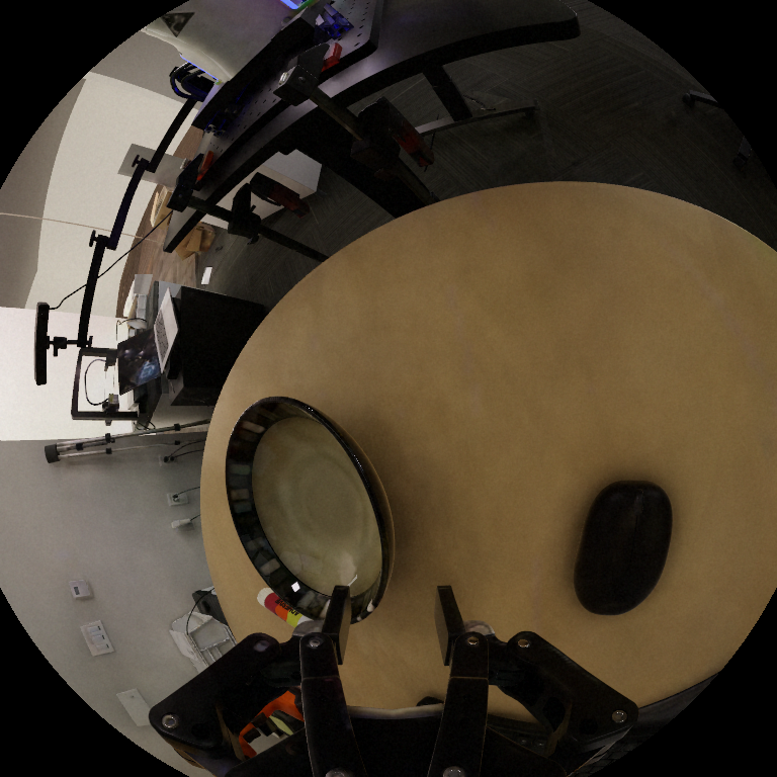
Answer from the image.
> How far forward must the end effector still travel before its fingertips draw level with the bowl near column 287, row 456? Report lengths in meters. Digits only.
0.150
> Point column 336, row 435 - right of the hand or not? Answer yes or no.
no
> Tell me whether the hand should shift up or down, as the wrist camera sees it, to point at the bowl.
up
> Looking at the image, is the bowl situated on the gripper's left or right?
left
> What is the projected distance from the fingertips to point column 543, row 546 along the approach direction? Report lengths in meters. Digits only.
0.041
